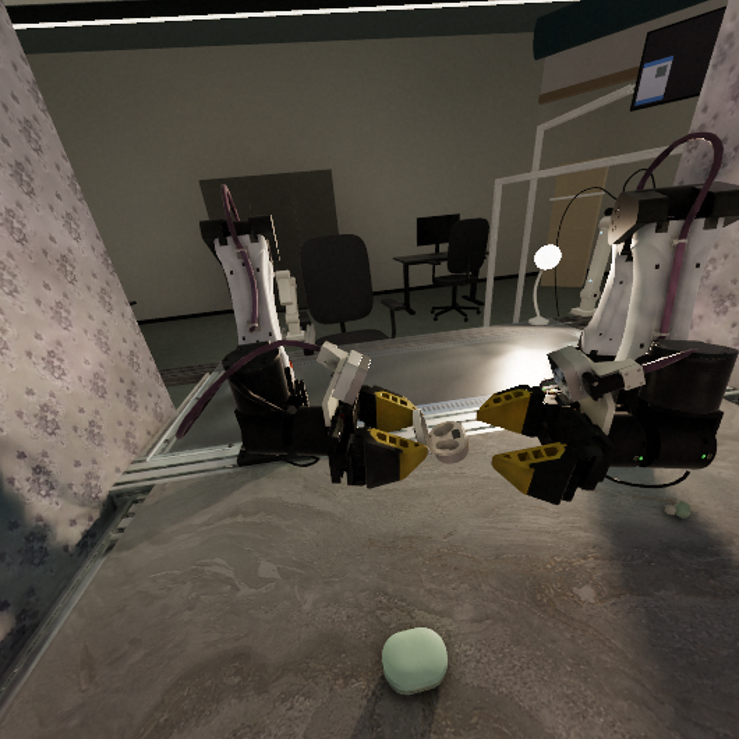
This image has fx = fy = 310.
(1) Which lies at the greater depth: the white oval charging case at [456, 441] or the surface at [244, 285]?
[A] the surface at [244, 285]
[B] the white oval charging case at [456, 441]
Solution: A
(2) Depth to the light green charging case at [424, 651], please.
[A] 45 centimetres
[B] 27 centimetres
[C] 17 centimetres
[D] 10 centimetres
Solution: B
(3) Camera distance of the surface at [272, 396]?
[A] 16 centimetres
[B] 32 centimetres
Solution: B
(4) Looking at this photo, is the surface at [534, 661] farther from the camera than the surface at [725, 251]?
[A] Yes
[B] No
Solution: B
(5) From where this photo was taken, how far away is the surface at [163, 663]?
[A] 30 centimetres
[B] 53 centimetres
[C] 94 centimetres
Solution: A
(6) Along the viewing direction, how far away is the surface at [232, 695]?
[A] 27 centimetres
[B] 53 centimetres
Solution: A
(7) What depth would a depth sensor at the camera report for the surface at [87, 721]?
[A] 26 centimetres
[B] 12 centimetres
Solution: A
